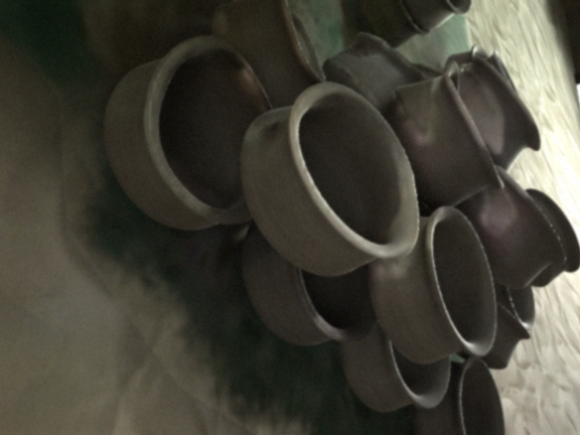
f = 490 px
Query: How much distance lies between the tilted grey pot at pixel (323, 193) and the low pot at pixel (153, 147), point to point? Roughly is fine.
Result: About 0.21 m, straight-line.
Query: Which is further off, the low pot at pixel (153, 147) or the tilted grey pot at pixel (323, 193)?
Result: The more distant is the tilted grey pot.
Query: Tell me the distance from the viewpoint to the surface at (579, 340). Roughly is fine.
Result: The depth is 1.79 m.
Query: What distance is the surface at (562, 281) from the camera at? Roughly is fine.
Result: It's roughly 1.80 m from the lens.
